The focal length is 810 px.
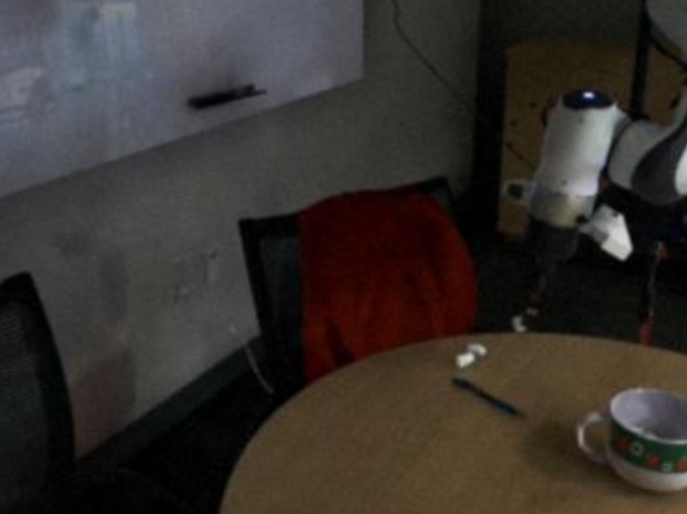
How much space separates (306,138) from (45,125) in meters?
1.14

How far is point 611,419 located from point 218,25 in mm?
1600

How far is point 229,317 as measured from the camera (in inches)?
102.09

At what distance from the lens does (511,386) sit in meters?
1.28

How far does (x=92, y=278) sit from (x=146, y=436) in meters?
0.56

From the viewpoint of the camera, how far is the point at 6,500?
111.9cm

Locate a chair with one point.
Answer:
(267, 256)

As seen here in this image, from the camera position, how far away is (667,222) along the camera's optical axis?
1681 mm

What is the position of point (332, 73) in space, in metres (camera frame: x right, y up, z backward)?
(-0.040, 0.641, -2.797)

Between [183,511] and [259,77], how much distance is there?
155.1 cm

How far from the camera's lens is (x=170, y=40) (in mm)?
2061

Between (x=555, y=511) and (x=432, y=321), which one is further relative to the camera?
(x=432, y=321)

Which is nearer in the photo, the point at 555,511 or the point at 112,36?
the point at 555,511

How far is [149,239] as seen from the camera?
86.30 inches

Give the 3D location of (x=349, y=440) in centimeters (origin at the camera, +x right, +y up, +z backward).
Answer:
(0.7, -25.3, -114.6)

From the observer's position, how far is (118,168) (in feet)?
6.68

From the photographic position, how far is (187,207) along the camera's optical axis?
2301mm

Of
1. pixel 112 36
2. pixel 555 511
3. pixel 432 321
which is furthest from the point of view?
pixel 112 36
